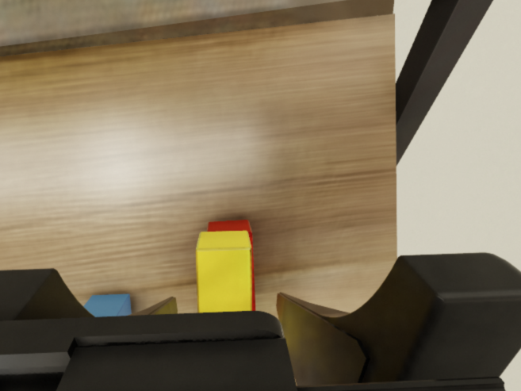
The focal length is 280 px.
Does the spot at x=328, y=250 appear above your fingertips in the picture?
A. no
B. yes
B
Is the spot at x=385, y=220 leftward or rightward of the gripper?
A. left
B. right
B
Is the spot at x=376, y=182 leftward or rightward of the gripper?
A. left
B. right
B
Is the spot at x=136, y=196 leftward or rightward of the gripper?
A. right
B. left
B
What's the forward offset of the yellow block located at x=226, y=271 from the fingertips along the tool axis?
0.2in
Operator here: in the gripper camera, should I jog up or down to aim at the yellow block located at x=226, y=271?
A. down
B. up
B
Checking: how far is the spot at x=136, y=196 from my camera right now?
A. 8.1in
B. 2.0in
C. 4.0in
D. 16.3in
A
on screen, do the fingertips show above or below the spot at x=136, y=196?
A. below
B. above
A
